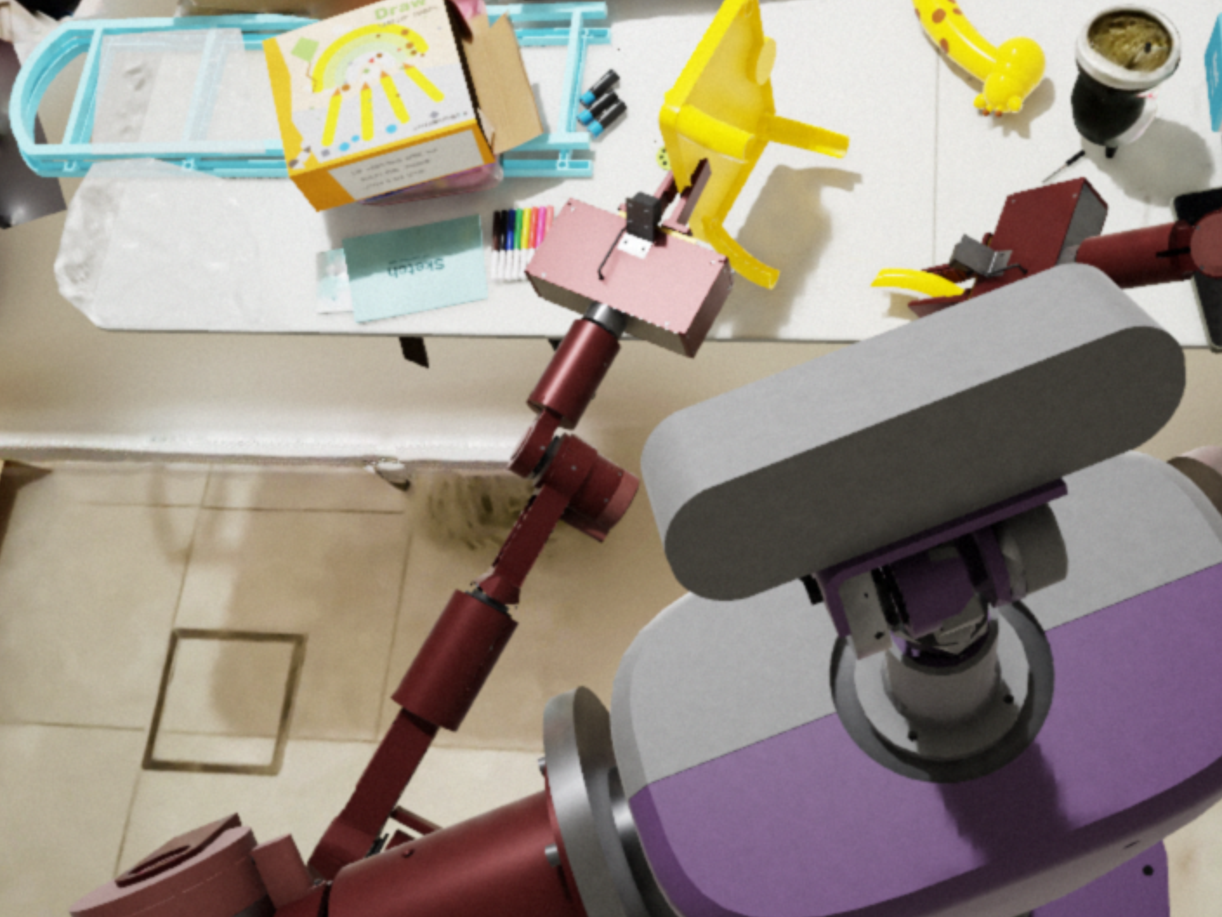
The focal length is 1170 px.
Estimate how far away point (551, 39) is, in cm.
128.2
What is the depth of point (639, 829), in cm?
48.4
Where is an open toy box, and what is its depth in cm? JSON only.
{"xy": [368, 129], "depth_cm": 113.1}
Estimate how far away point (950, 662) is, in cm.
42.1
